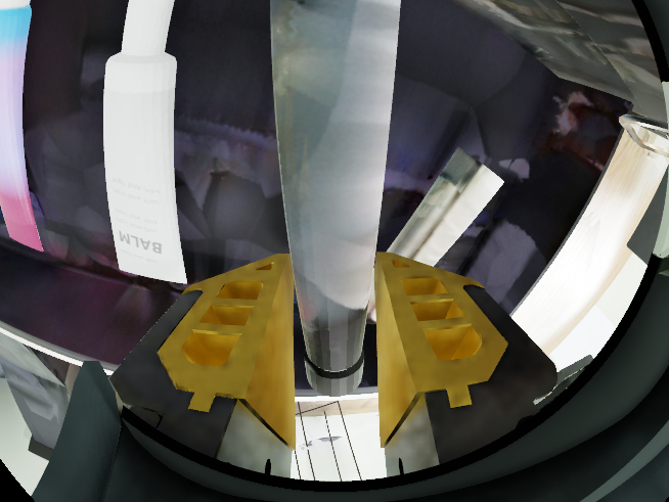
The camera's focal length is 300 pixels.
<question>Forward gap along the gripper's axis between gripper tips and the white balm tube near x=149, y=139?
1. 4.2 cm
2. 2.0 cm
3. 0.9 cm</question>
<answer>2</answer>
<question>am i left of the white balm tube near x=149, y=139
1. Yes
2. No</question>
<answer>2</answer>
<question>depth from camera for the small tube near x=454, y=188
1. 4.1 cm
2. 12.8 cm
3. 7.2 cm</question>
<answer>2</answer>
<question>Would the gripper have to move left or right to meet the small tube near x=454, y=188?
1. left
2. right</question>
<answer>2</answer>
